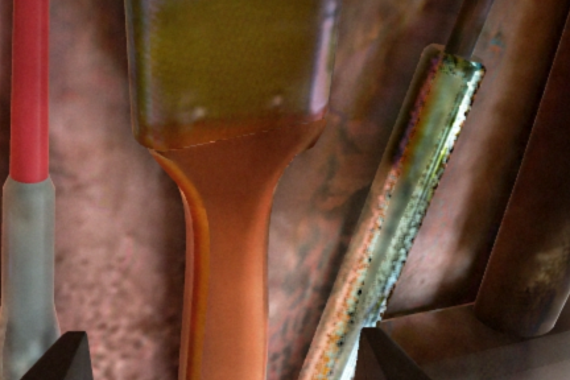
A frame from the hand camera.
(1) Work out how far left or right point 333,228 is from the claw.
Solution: From here, 24 mm to the right.
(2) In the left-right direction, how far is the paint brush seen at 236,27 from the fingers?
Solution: Roughly 3 mm to the right for the paint brush.
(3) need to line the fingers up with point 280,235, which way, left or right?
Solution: That's right.
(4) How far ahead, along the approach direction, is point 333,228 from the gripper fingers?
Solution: That'd be 53 mm.
